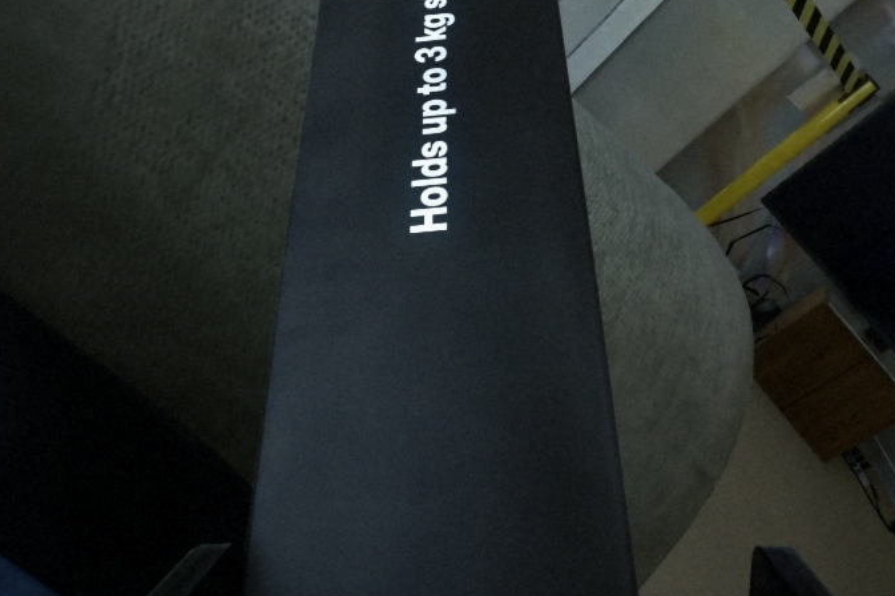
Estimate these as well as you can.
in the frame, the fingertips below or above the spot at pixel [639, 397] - Below
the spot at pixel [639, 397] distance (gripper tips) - 25.2 cm
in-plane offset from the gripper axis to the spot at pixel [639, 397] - Right: 7.2 cm, down: 3.8 cm
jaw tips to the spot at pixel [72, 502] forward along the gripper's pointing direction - 3.3 cm
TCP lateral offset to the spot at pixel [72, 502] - Left: 10.1 cm
